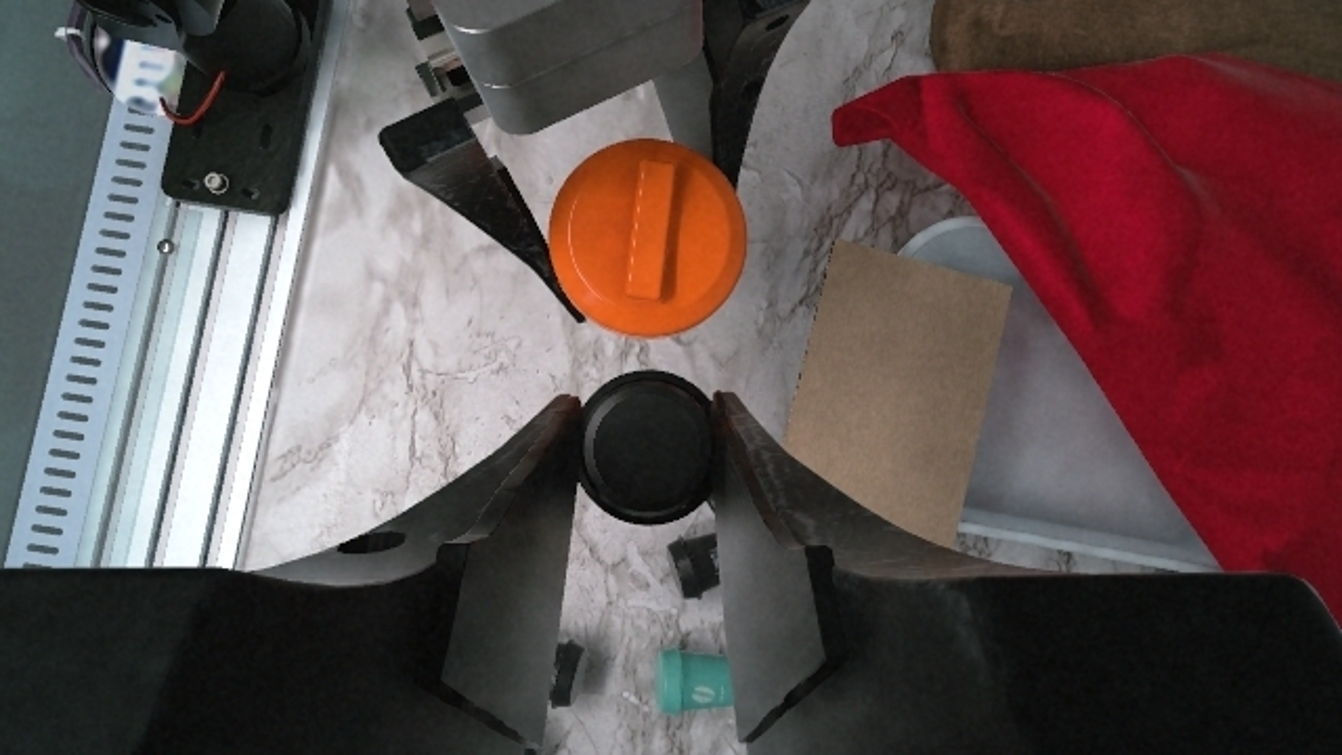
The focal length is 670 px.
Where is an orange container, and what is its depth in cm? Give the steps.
Pixel: (653, 259)
Opposite edges: (603, 149), (693, 329)
Span in the image = sqrt((693 - 603)**2 + (329 - 149)**2) = 201 px
True span ~ 6.5 cm
Distance = focal length * true span / span in the image = 670 * 6.5 / 201 = 21.7 cm
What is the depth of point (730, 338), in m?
0.401
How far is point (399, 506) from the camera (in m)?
0.389
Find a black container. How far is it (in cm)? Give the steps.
Pixel: (623, 439)
Opposite edges: (578, 449), (715, 449)
Span in the image = 715 - 578 = 137 px
True span ~ 2.5 cm
Distance = focal length * true span / span in the image = 670 * 2.5 / 137 = 12.2 cm
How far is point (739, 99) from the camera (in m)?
0.202
